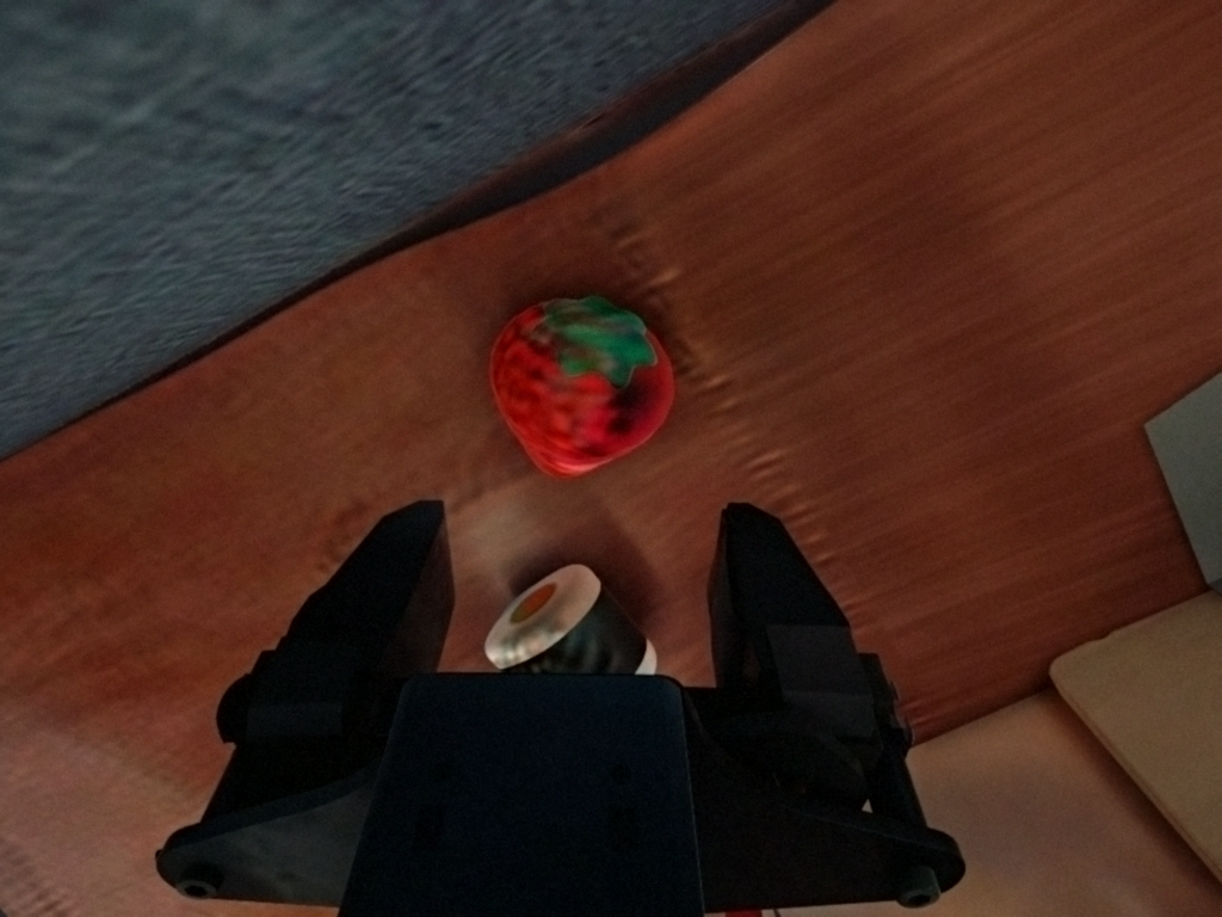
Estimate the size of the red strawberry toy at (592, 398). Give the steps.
True size: about 4.1 cm
Edge pixels: (538, 303), (624, 454)
Size in pixels = sqrt((624 - 538)^2 + (454 - 303)^2) = 174 px
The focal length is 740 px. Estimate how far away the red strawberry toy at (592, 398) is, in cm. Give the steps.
Depth = focal length * true size / size in pixels = 740 * 4.1 / 174 = 17.4 cm
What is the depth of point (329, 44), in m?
0.083
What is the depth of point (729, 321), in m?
0.194
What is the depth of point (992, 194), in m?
0.182
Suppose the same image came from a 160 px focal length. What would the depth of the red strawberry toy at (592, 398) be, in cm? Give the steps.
Depth = focal length * true size / size in pixels = 160 * 4.1 / 174 = 3.8 cm
